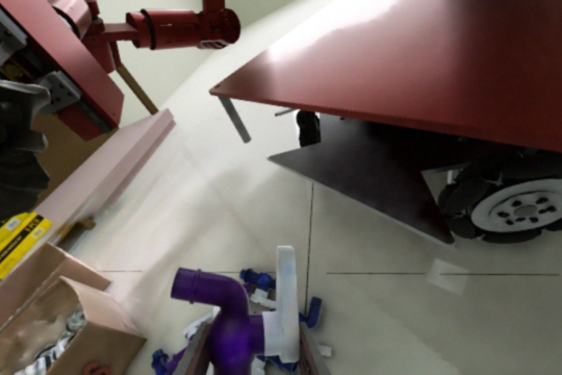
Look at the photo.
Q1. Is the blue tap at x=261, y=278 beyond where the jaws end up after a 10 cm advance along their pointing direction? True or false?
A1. True

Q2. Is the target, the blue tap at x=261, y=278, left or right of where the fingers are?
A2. Right

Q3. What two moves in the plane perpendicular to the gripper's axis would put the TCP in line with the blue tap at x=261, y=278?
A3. Right: 1.1 cm / down: 4.7 cm

